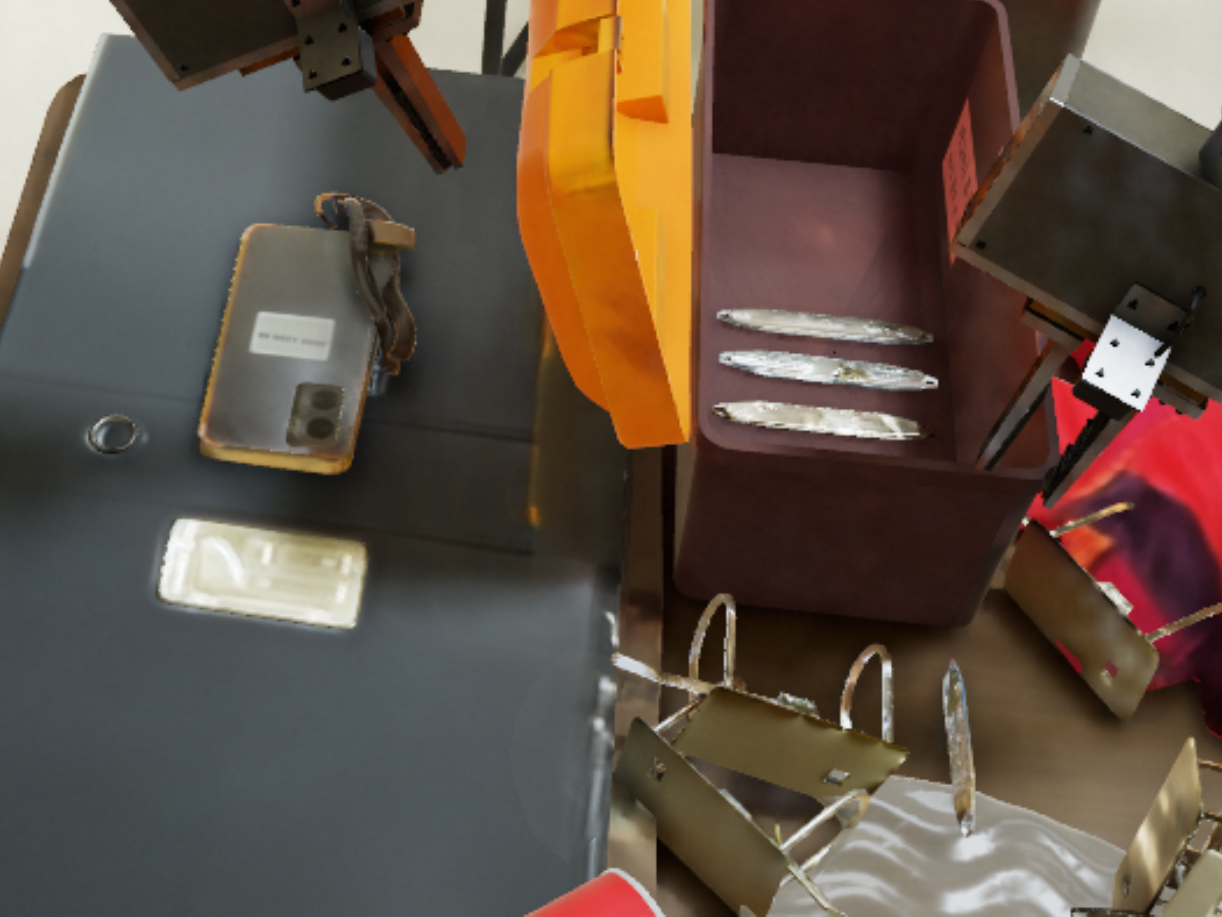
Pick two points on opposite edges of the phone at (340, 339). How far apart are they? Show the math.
True size ≈ 10.2 cm
Opposite edges: (226, 313), (409, 356)
Size in the image = sqrt((409 - 226)^2 + (356 - 313)^2) = 188 px
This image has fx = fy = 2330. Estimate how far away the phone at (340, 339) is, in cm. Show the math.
Distance = focal length * true size / size in the image = 2330 * 10.2 / 188 = 126.4 cm
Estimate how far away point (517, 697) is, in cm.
109.0
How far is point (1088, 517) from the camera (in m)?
1.157
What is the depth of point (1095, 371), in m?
0.932
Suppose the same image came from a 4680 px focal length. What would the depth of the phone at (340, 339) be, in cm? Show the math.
Distance = focal length * true size / size in the image = 4680 * 10.2 / 188 = 253.9 cm
